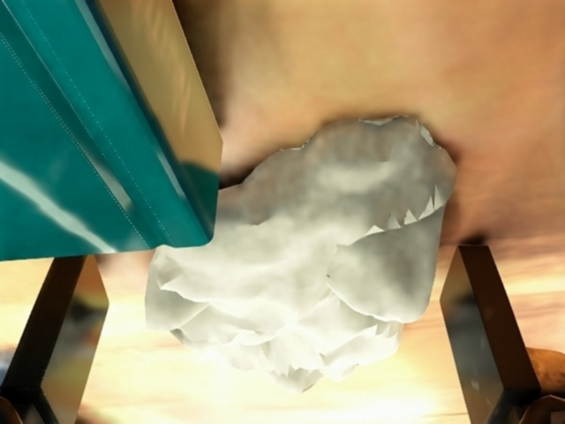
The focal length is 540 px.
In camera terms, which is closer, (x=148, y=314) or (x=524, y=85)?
(x=524, y=85)

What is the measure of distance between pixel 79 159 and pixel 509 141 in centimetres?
7.3

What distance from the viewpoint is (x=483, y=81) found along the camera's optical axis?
8.5 cm

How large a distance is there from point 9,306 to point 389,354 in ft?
0.371

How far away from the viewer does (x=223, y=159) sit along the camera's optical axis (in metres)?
0.102

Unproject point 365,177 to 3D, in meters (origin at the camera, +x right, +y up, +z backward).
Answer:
(0.015, 0.006, -0.096)

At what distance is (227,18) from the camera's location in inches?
3.01

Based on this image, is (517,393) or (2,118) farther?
(517,393)

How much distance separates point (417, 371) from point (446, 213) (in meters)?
0.103

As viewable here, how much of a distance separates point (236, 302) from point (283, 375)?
2.48 inches

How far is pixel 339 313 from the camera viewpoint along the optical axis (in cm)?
13.5

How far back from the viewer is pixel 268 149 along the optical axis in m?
0.099

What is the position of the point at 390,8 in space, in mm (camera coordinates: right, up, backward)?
(15, 28, -75)

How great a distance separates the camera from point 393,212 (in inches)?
3.95

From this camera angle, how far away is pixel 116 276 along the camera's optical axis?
141 mm

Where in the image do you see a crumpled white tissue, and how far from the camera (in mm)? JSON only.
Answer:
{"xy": [309, 292], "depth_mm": 121}

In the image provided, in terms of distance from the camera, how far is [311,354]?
155 millimetres

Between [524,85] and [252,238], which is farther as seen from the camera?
[252,238]
